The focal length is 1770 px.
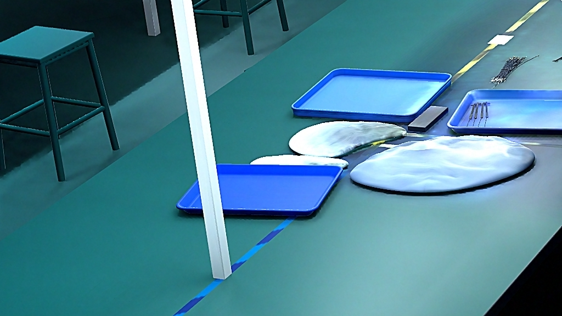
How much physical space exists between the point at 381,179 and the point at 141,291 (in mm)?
654

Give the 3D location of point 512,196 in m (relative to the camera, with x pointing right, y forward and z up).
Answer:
(0.510, 3.891, -0.085)

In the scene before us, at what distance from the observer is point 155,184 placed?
420.1 cm

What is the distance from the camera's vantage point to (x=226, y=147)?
14.321ft

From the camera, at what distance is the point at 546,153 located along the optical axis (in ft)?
13.405

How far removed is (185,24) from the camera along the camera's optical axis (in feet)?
11.388

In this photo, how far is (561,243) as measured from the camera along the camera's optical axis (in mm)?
5364

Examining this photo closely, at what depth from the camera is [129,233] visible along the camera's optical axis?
3959 mm

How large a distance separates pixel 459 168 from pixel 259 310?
0.692m

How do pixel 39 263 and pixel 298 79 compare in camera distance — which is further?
pixel 298 79

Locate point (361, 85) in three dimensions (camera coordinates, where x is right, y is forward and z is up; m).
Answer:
(0.211, 4.642, 0.189)

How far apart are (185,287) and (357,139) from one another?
30.22 inches

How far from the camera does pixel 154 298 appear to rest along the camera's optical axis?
3.642 meters

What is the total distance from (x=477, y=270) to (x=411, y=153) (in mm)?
575

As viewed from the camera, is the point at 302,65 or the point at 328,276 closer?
the point at 328,276

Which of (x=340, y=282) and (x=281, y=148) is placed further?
(x=281, y=148)

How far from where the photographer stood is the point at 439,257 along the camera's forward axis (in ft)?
12.006
